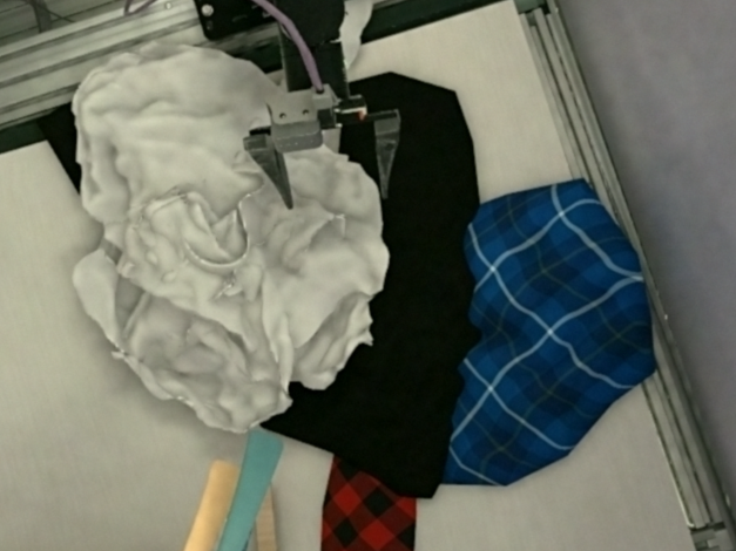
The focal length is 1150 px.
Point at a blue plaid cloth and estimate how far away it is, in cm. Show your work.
Location: (579, 342)
Edge pixels: (544, 467), (571, 179)
Span in the image = sqrt((571 - 544)^2 + (467 - 179)^2) = 289 px
Physical span ≈ 31.4 cm
Distance from the camera = focal length * physical span / span in the image = 1150 * 31.4 / 289 = 124.9 cm
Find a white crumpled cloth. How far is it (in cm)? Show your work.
Location: (156, 143)
Edge pixels: (87, 74), (332, 380)
Span in the image = sqrt((332 - 87)^2 + (380 - 74)^2) = 392 px
Physical span ≈ 42.7 cm
Distance from the camera = focal length * physical span / span in the image = 1150 * 42.7 / 392 = 125.3 cm
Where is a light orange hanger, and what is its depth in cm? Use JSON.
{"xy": [213, 512], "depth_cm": 87.2}
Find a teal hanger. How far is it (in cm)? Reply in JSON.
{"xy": [251, 478], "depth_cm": 85.9}
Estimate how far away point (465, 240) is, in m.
1.255
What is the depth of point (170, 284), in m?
1.198
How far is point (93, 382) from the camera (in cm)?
131.1
